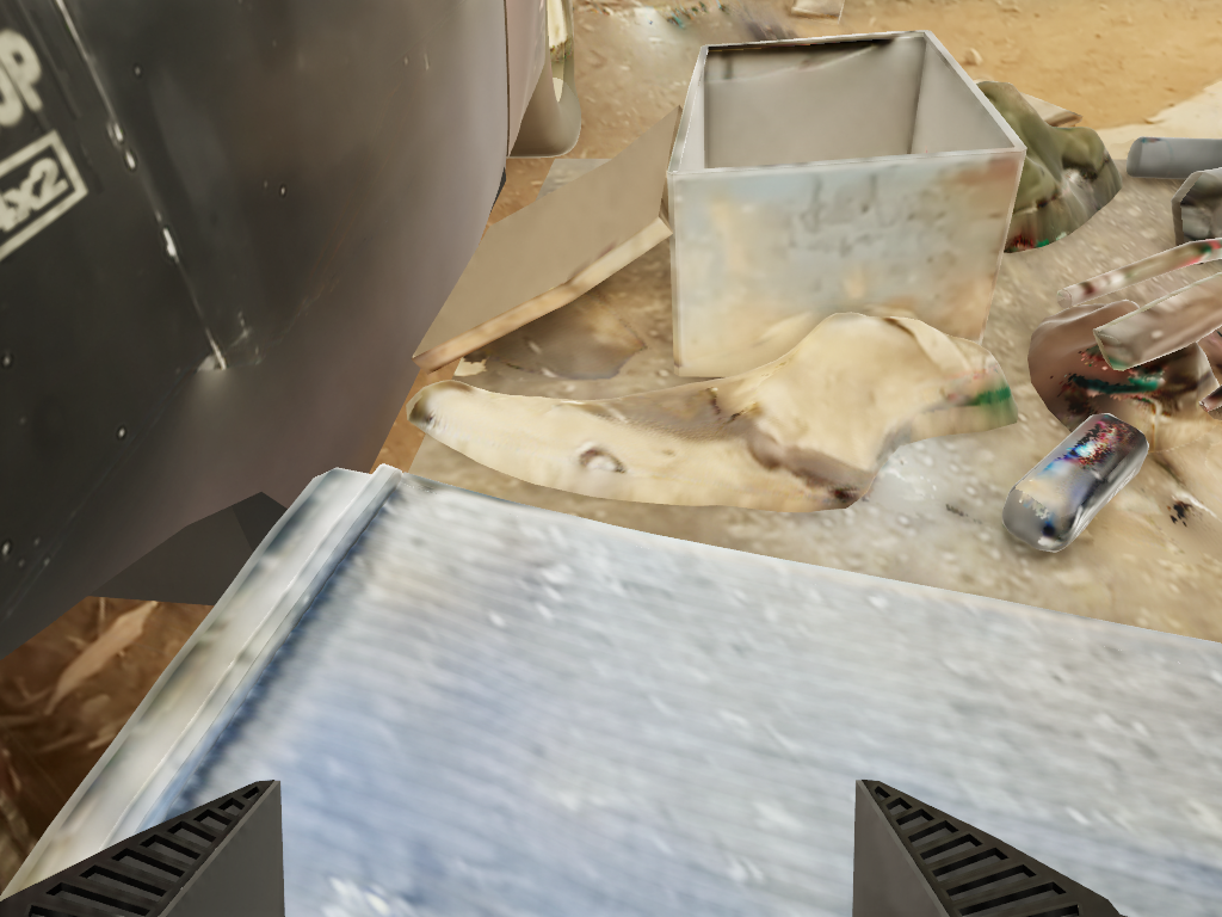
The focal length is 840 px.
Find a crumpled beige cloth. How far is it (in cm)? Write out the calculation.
Pixel: (760, 426)
Endpoints: (495, 470), (1007, 382)
Span in pixels = sqrt((1007 - 495)^2 + (470 - 382)^2) = 520 px
Actual span ≈ 32.9 cm
Depth = focal length * actual span / span in pixels = 840 * 32.9 / 520 = 53.1 cm
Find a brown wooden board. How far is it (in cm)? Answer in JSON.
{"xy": [606, 203], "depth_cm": 63.0}
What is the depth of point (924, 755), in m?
0.322
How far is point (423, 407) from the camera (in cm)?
56.9
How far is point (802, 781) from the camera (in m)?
0.318
